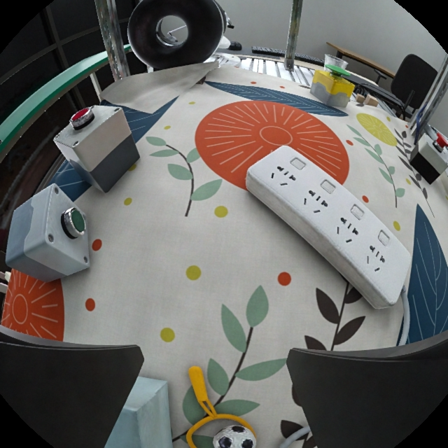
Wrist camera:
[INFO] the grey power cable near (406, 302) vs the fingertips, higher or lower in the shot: higher
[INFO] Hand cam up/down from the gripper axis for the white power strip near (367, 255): up
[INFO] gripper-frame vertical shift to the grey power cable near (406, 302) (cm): 2.9 down
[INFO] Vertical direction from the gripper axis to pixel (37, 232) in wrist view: up
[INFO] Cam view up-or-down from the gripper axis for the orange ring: down
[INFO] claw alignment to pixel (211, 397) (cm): 0.5 left and 8.8 down
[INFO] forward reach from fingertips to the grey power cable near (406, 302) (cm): 4.6
